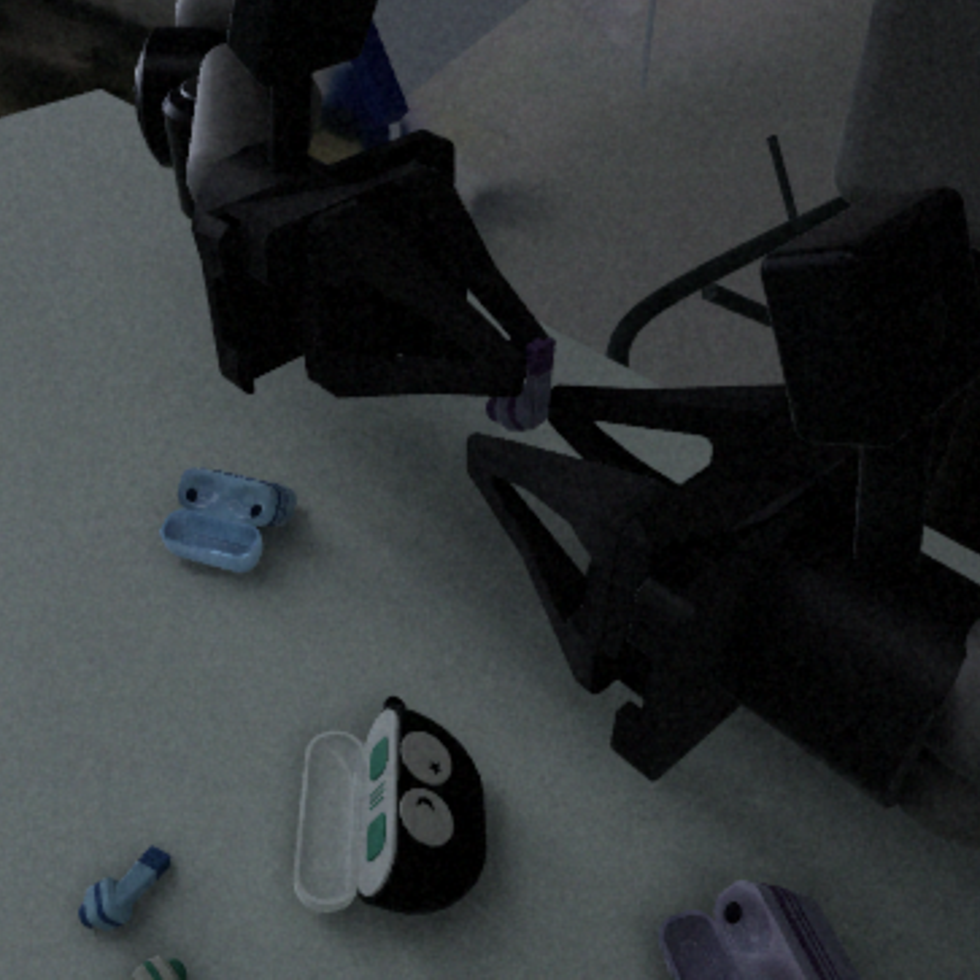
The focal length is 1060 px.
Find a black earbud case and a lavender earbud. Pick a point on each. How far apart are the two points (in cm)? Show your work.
Black earbud case: pixel (392, 838), depth ≈ 33.5 cm
Lavender earbud: pixel (525, 414), depth ≈ 33.0 cm
Difference in the image plane ≈ 14.0 cm
Depth difference = 33.5 − 33.0 = 0.5 cm
Total distance = √(difference in the image plane² + depth difference²) = √(14.0² + 0.5²) = 14.0 cm
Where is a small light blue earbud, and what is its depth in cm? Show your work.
Position in the image: (106, 903)
Edge pixels: (81, 921), (169, 864)
Span in pixels = √((169 − 81)² + (921 − 864)²) = 105 px
Real span ≈ 3.4 cm
Distance from the camera = focal length × real span ÷ span in pixels = 1060 × 3.4 ÷ 105 = 34.3 cm
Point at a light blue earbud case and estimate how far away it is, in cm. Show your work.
Position in the image: (230, 535)
Edge pixels: (214, 566), (239, 475)
Span in pixels = √((239 − 214)² + (566 − 475)²) = 94 px
Real span ≈ 4.2 cm
Distance from the camera = focal length × real span ÷ span in pixels = 1060 × 4.2 ÷ 94 = 47.4 cm
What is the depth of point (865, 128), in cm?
55.1
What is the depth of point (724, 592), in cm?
23.9
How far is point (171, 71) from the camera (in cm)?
46.8
